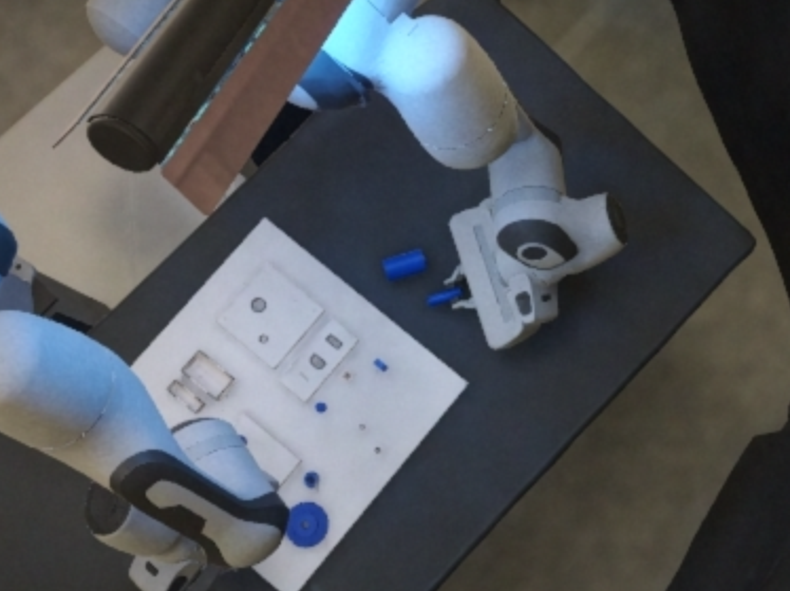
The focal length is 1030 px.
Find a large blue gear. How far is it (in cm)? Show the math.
Position in the image: (298, 520)
Edge pixels: (301, 502), (310, 546)
Span in the image = sqrt((310 - 301)^2 + (546 - 502)^2) = 45 px
Actual span ≈ 6.1 cm
Distance from the camera = focal length * actual span / span in the image = 1030 * 6.1 / 45 = 139.6 cm
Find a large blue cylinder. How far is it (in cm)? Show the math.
Position in the image: (417, 264)
Edge pixels: (384, 271), (424, 259)
Span in the image = sqrt((424 - 384)^2 + (271 - 259)^2) = 42 px
Actual span ≈ 5.9 cm
Distance from the camera = focal length * actual span / span in the image = 1030 * 5.9 / 42 = 144.7 cm
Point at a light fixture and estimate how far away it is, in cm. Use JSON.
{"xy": [138, 140], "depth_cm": 63.6}
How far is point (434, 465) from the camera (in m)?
1.463
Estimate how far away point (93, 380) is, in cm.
92.1
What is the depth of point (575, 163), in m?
1.554
